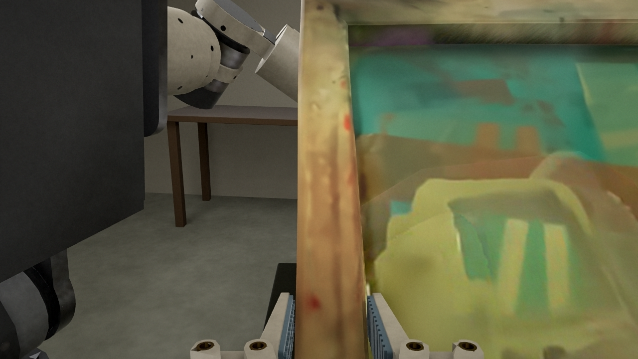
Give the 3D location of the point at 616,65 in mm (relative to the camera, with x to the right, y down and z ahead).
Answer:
(233, -89, 304)

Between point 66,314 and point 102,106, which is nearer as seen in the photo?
point 102,106

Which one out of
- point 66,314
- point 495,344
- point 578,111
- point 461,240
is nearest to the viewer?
point 495,344

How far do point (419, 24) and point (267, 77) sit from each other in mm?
388

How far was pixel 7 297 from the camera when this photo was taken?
1.108ft

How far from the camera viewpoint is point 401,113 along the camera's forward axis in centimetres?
27.8

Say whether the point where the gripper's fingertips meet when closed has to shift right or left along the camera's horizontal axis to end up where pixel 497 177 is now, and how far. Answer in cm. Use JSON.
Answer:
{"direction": "right", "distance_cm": 11.0}

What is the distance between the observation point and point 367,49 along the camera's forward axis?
1.018ft

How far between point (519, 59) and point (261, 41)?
1.366ft

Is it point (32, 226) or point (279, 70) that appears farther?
point (279, 70)

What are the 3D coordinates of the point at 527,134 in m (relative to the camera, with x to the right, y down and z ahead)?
(0.145, -0.031, 0.270)

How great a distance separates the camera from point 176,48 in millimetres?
471

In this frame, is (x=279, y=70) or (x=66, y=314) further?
(x=279, y=70)

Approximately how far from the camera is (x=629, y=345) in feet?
0.667

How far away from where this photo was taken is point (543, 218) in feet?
0.783

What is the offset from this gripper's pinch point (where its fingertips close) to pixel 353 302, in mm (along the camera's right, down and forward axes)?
(11, -8, -7)

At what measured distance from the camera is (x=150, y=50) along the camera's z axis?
1.309 ft

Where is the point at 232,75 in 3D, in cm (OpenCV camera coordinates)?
(-14.2, -17.2, 63.9)

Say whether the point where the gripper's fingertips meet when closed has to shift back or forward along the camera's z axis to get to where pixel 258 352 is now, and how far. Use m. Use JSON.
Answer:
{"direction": "back", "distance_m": 0.067}

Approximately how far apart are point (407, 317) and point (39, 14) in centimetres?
31.4

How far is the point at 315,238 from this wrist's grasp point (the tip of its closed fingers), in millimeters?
38

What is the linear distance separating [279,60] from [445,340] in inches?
20.20

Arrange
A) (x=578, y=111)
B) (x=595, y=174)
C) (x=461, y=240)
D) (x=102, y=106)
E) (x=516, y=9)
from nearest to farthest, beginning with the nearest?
1. (x=461, y=240)
2. (x=595, y=174)
3. (x=578, y=111)
4. (x=516, y=9)
5. (x=102, y=106)

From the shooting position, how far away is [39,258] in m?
0.308

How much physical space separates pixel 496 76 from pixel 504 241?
0.136m

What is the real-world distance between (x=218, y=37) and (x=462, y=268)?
524mm

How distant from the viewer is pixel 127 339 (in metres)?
1.677
